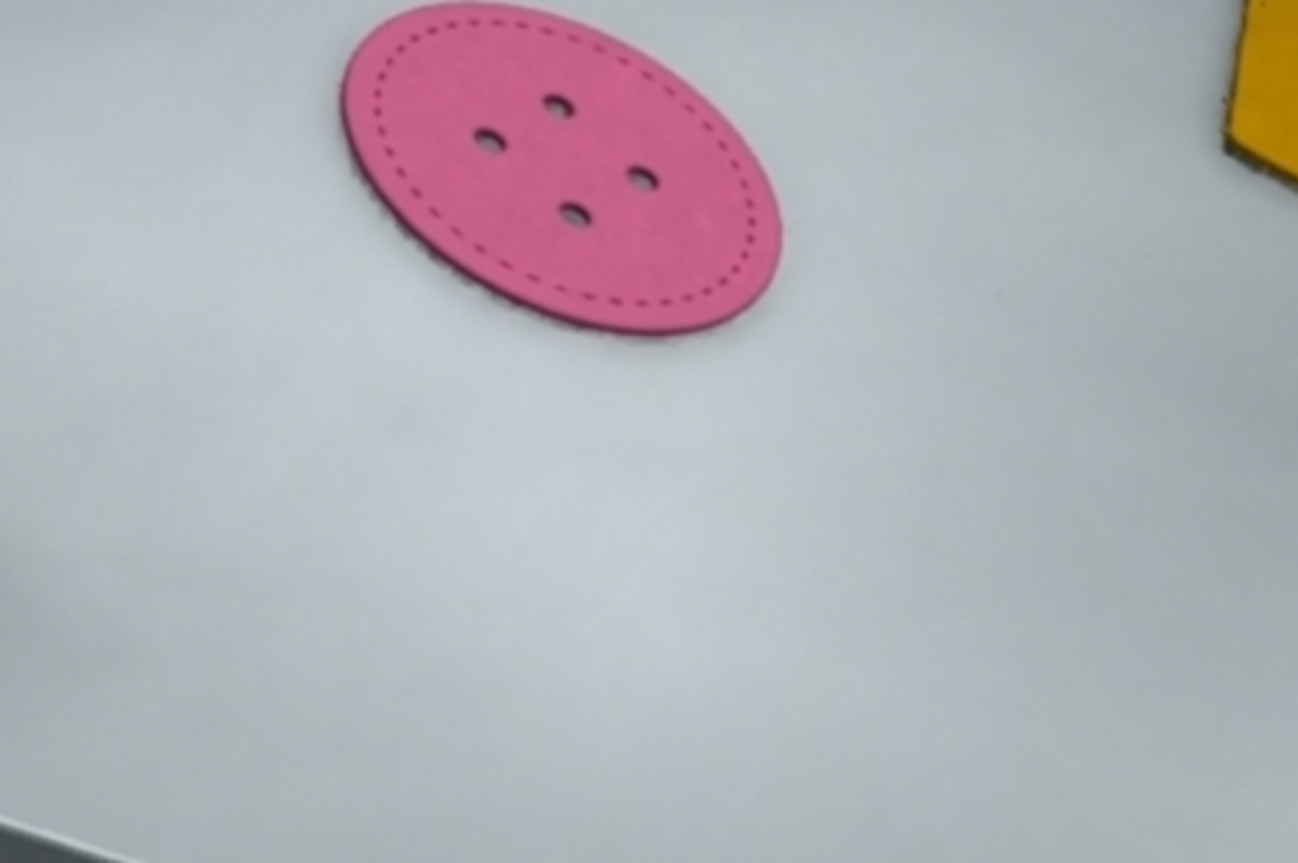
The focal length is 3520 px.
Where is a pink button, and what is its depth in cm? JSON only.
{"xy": [452, 197], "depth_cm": 58.6}
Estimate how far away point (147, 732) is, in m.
0.48
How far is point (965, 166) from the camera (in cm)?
65.6
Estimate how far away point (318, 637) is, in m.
0.51
